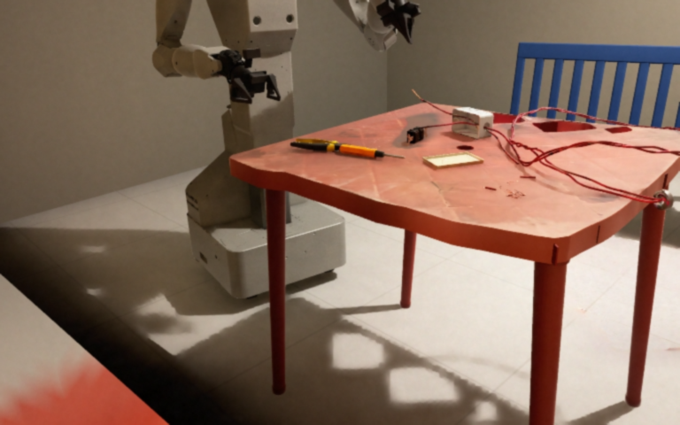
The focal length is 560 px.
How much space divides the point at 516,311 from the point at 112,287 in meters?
1.578

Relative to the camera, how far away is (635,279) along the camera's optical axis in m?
2.202

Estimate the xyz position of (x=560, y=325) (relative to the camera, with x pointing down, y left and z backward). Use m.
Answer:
(0.192, -0.374, -0.949)

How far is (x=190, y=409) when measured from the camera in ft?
5.208

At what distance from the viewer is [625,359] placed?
5.704ft

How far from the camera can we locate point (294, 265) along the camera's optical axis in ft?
6.893

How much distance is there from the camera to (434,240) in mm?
2590

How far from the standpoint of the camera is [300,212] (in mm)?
2272

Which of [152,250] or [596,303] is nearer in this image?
[596,303]

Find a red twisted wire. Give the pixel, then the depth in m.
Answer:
(665, 204), 0.962 m

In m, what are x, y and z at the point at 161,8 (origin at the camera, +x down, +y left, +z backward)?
(-0.668, 0.584, -1.828)

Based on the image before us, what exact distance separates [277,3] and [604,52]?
172.1 centimetres

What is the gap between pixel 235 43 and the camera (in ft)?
6.194

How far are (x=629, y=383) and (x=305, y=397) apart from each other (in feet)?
2.970

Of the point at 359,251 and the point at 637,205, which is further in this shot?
the point at 359,251

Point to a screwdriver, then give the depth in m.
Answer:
(349, 149), 1.293 m

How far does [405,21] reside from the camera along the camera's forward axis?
1609 mm

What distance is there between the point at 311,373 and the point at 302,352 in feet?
0.361

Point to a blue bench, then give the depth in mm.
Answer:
[640,54], 2607 mm

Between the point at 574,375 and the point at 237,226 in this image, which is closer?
the point at 574,375

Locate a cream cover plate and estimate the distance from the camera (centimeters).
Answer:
[470,160], 122.1 centimeters
